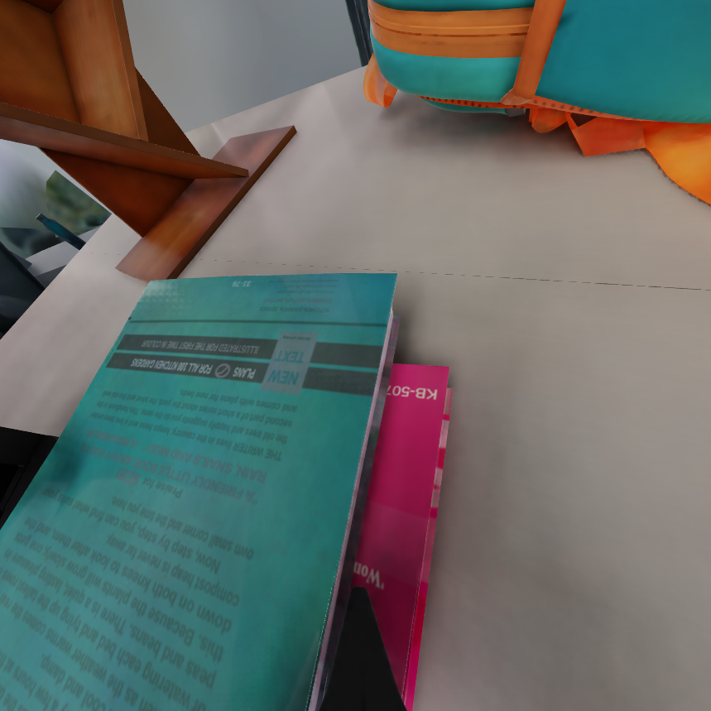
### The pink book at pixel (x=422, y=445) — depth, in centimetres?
12.0 centimetres

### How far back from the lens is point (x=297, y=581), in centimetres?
7.9 centimetres

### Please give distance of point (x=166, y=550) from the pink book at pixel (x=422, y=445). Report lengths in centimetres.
10.9 centimetres

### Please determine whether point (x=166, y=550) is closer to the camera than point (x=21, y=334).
Yes

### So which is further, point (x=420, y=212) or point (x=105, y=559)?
Point (x=420, y=212)

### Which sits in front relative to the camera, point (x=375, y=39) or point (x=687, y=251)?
Point (x=687, y=251)

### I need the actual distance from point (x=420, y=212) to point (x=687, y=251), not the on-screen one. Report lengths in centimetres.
16.6 centimetres

